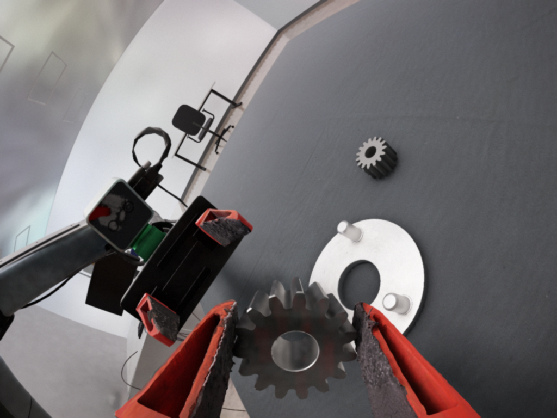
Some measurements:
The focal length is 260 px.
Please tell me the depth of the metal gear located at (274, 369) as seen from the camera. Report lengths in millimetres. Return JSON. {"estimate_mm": 74}
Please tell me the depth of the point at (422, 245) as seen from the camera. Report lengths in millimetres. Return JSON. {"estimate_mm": 200}
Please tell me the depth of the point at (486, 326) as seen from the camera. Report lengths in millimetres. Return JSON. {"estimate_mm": 127}
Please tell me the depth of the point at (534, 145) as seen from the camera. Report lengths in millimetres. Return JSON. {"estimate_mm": 132}
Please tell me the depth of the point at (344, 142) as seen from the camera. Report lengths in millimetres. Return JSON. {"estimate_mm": 348}
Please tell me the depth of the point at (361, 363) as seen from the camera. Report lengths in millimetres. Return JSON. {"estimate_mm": 69}
